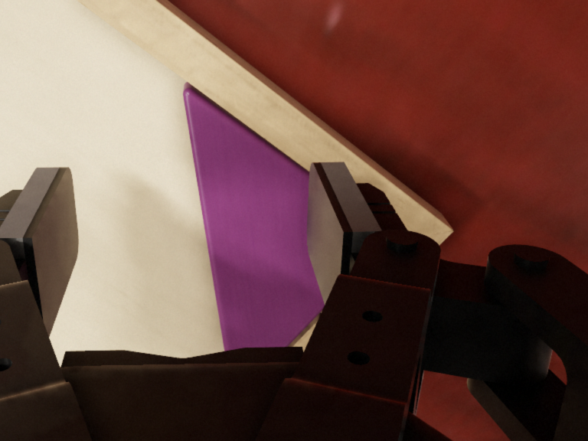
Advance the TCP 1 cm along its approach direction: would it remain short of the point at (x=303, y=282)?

yes

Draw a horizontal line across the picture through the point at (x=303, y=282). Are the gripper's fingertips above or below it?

above

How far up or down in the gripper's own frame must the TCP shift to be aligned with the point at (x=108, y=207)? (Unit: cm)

1.4 cm down

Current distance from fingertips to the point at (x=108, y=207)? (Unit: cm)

about 4.4 cm

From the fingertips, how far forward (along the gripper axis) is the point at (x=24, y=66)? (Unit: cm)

about 3.4 cm

